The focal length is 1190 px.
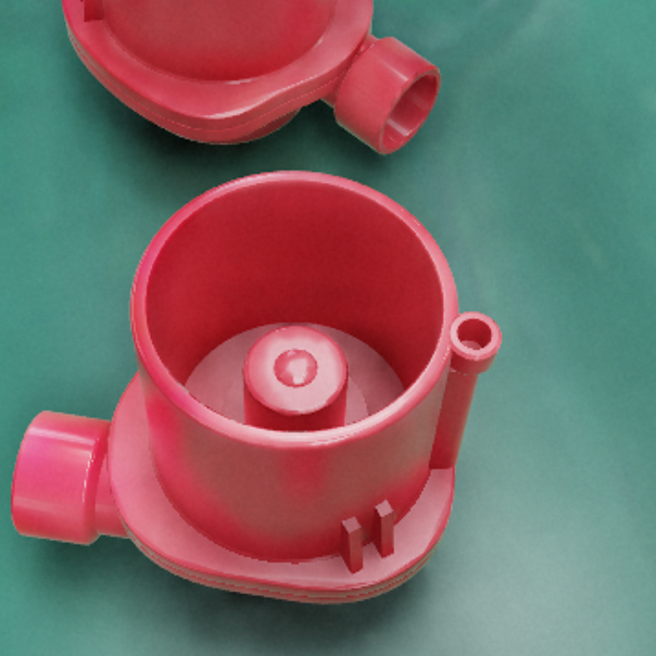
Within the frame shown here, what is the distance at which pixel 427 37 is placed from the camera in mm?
280

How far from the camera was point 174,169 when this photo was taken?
0.258 meters

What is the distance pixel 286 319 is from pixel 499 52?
10.8 centimetres

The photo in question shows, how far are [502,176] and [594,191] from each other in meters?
0.020

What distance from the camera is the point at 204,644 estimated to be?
206 mm

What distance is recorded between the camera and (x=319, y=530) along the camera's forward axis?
0.176 meters

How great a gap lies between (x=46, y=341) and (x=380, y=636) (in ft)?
0.283

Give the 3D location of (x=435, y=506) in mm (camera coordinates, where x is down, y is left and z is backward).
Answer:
(29, -17, -190)

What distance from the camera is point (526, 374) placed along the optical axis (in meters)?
0.235

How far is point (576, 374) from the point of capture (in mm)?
235

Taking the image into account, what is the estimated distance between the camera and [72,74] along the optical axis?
270 mm

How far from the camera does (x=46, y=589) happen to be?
0.210 metres

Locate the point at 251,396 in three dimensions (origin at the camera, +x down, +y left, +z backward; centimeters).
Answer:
(1.0, 1.1, -17.7)

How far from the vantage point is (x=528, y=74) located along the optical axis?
0.904 ft

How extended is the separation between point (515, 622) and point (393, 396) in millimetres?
48

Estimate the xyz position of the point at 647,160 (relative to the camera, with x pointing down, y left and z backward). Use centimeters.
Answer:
(-3.8, -7.2, -26.4)
